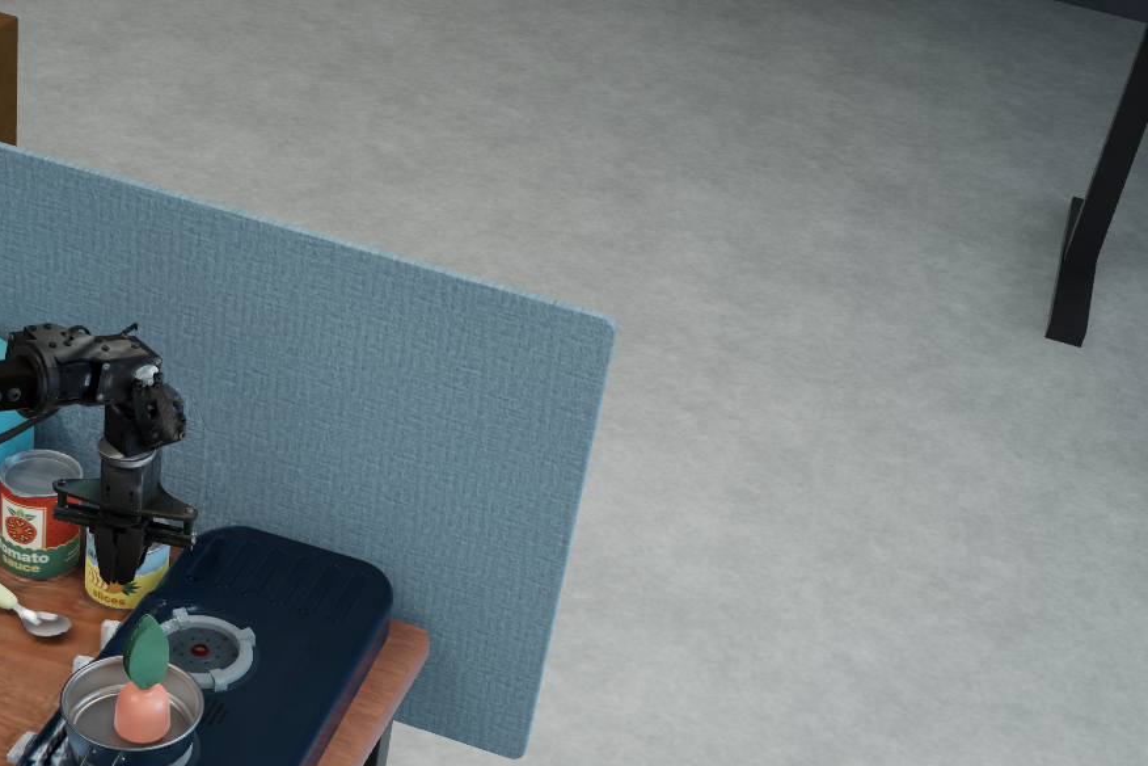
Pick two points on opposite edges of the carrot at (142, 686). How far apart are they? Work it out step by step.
Actual span ≈ 9.0 cm
Edge pixels: (142, 616), (142, 742)
Span in pixels = 742 - 616 = 126 px
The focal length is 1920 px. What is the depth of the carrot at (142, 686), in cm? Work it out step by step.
Depth = focal length · actual span / span in pixels = 1920 · 9.0 / 126 = 137.1 cm
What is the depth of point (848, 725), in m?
2.645
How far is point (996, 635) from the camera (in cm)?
287.0
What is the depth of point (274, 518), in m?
1.579
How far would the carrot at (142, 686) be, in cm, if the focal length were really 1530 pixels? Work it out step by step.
Depth = focal length · actual span / span in pixels = 1530 · 9.0 / 126 = 109.3 cm
